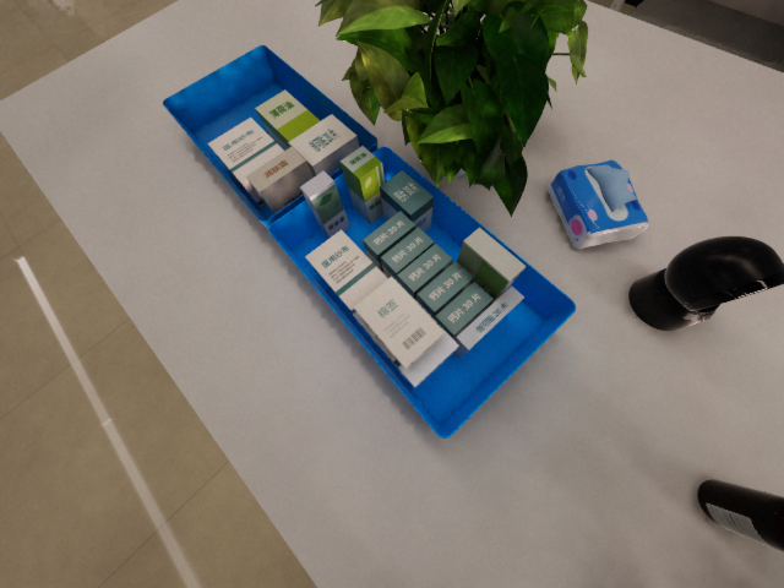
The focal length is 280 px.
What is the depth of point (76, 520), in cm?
101.5
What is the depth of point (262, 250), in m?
0.497
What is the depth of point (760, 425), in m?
0.358
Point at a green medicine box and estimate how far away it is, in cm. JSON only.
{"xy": [365, 200], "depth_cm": 43.7}
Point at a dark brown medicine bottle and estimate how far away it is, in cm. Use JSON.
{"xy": [753, 517], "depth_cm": 27.8}
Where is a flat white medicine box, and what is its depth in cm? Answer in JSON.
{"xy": [412, 322], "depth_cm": 33.2}
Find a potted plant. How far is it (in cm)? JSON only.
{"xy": [494, 88], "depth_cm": 31.5}
